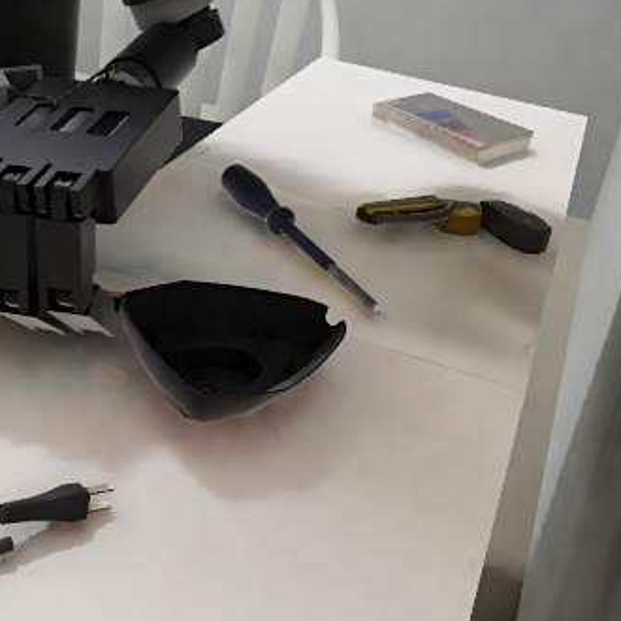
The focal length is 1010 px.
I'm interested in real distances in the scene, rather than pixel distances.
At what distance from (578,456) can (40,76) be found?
36.32 inches

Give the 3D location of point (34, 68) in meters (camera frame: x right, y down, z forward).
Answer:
(-0.198, -0.173, 0.698)

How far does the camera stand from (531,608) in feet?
4.603

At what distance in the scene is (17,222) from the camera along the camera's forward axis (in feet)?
1.894

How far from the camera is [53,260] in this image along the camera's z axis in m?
0.583

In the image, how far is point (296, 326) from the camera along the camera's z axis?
0.680 metres

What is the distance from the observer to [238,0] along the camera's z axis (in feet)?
6.341

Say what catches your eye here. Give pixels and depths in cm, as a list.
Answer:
- dark blue screwdriver (281, 219): 85.5 cm
- grey rectangular box (413, 115): 116.4 cm
- black shell (245, 349): 66.1 cm

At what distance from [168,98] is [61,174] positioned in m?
0.124

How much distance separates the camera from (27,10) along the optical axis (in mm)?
994

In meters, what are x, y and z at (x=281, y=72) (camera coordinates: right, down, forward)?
(-0.058, -0.470, 1.961)

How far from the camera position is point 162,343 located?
2.129 feet

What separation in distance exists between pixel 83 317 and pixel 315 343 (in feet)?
0.512

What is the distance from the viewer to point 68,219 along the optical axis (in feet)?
1.890
